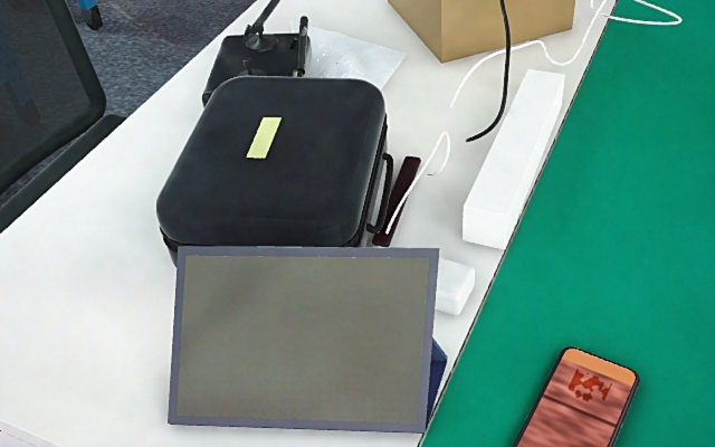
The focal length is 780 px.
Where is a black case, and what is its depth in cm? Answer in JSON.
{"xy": [325, 140], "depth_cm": 81.2}
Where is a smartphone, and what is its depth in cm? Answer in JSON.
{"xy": [587, 396], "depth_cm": 65.5}
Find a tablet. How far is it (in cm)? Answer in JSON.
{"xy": [270, 339], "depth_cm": 66.0}
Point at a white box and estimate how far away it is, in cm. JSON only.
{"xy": [488, 222], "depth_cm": 79.0}
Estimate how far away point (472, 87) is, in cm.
103.0
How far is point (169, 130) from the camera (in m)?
1.01
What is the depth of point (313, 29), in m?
1.17
